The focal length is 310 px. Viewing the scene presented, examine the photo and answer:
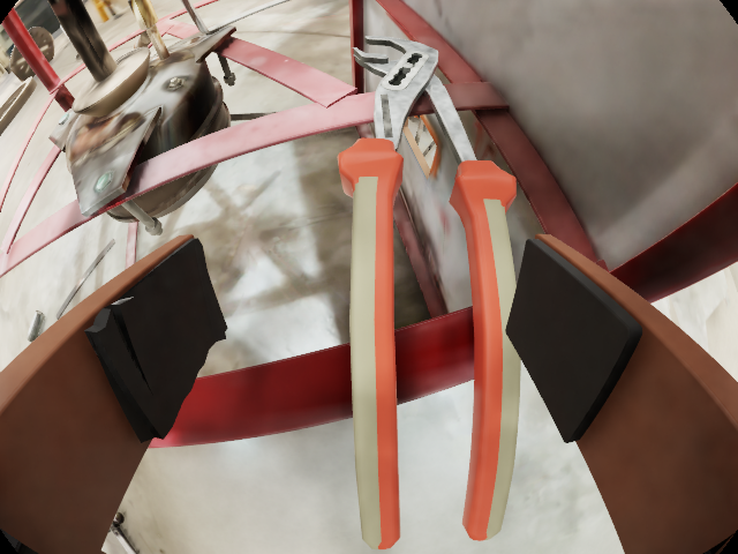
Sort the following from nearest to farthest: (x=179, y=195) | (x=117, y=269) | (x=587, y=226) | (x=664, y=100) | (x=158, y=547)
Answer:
(x=664, y=100)
(x=587, y=226)
(x=179, y=195)
(x=158, y=547)
(x=117, y=269)

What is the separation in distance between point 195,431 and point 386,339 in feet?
0.316

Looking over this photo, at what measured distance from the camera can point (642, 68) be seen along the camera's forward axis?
0.245 feet

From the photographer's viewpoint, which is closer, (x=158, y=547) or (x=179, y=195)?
(x=179, y=195)

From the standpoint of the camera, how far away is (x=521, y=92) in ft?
0.541

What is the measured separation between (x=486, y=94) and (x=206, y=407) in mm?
255

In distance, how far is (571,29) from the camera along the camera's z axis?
0.330ft

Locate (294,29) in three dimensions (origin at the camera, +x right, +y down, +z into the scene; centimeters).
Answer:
(-26.8, -89.0, 83.5)

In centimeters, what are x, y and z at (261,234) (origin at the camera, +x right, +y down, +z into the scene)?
(-20.2, -7.9, 55.0)

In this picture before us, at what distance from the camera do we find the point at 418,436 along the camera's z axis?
0.436m

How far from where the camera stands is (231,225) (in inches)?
21.91

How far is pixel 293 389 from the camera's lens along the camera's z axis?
11.9 cm

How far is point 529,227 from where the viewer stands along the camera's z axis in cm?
21.2

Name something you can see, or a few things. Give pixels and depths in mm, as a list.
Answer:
- dark flat steel bar (110,245): 539 mm
- red handled pliers (371,312): 111 mm

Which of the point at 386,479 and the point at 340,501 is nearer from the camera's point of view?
the point at 386,479

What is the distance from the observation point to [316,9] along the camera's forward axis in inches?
35.53

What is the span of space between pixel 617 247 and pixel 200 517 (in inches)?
26.27

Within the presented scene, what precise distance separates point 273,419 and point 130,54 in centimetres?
30.4
